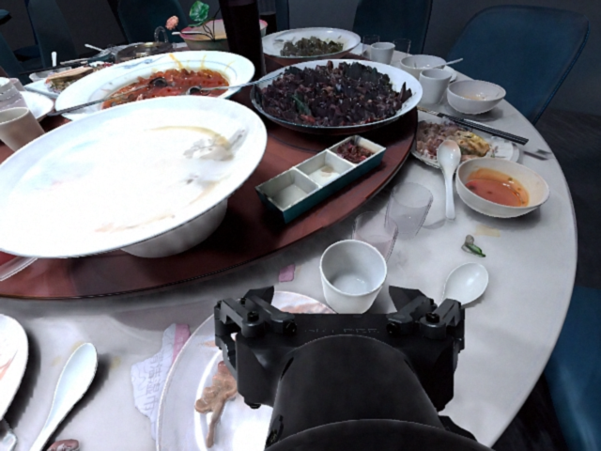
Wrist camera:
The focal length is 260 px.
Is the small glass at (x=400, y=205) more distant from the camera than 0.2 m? yes
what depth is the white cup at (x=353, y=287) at 340 mm
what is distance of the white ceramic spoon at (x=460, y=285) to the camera 336 mm
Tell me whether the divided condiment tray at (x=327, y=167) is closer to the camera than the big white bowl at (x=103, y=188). no
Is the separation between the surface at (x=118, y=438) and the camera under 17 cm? no
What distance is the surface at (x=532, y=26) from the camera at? 930 mm
